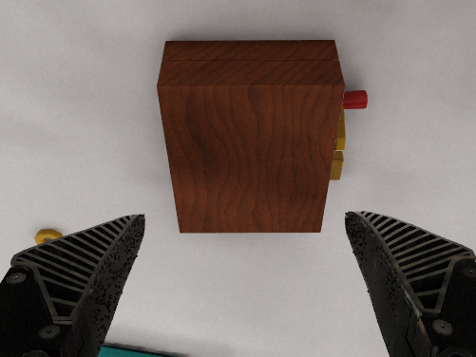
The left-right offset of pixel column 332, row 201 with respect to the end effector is 4.3 centimeters to the right.
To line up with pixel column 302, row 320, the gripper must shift right.
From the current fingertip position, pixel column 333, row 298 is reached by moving 5.5 centimeters to the right, 11.3 centimeters down and 6.4 centimeters forward.
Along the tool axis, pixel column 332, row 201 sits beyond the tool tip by 3.5 centimeters.
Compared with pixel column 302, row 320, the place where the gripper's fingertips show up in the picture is higher.
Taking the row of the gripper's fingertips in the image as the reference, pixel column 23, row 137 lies above it.
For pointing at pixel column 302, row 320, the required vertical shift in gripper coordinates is down.
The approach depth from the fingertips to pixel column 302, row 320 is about 7.3 centimeters.
